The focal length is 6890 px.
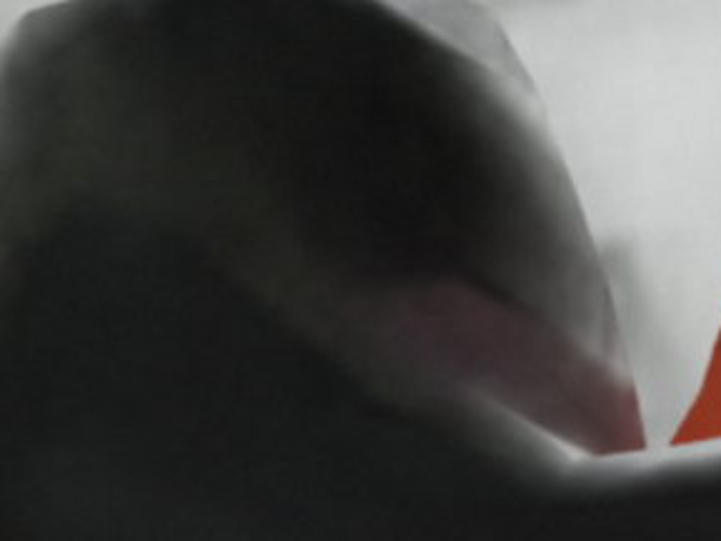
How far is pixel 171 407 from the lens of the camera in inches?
38.41

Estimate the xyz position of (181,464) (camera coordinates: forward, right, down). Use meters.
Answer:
(0.967, -0.025, 0.027)

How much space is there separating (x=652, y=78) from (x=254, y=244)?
10.5 cm

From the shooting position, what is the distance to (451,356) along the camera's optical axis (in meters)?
0.990

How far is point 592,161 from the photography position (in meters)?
1.075

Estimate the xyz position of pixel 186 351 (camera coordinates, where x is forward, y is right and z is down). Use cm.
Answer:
(98.3, -2.5, 1.2)

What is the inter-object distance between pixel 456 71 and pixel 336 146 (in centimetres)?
3.0

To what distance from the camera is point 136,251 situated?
0.996m

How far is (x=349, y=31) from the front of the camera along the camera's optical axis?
40.39 inches

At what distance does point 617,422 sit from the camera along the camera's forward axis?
1.003 metres

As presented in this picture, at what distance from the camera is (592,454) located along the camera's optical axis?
0.993 m

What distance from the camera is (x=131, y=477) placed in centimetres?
96.5

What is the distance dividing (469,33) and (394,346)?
0.074 m

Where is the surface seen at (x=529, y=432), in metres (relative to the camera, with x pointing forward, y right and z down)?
(0.974, 0.024, 0.023)

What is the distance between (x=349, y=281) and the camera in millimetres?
994

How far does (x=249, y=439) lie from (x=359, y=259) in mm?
40
